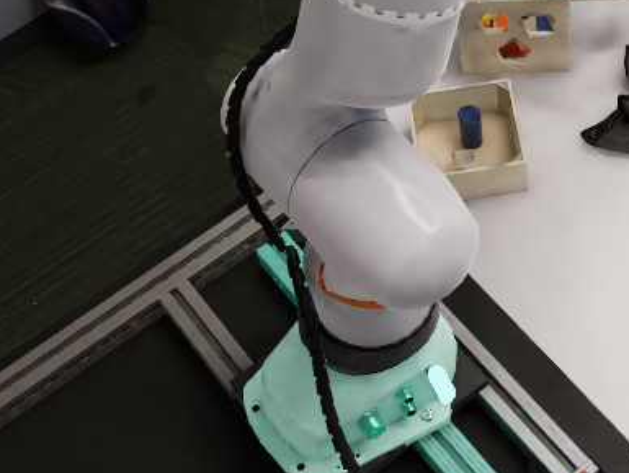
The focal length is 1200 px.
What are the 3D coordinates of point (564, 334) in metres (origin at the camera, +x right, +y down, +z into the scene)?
(0.287, 0.113, 1.360)

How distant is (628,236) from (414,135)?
0.287 m

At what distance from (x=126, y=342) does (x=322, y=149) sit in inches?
20.40

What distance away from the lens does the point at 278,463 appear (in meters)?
1.205

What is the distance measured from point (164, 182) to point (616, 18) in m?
1.170

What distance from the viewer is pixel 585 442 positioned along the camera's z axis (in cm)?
119.2

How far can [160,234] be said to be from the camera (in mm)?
2428

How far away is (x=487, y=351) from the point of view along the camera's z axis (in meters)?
1.222

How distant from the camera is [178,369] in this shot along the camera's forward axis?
4.288 ft

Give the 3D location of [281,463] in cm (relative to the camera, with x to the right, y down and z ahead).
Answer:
(-3.1, 22.2, 117.6)

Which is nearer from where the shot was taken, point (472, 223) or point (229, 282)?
point (472, 223)

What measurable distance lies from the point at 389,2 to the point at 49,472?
2.351 ft

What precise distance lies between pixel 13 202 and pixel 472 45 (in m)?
1.313

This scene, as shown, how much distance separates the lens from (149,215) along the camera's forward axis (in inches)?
96.75

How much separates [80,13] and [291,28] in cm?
176.8

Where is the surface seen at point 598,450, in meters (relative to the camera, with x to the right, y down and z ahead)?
(0.285, 0.215, 1.186)

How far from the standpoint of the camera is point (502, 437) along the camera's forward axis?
120.9 cm

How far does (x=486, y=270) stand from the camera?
1420 mm

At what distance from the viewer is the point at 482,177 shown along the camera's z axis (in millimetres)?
1436
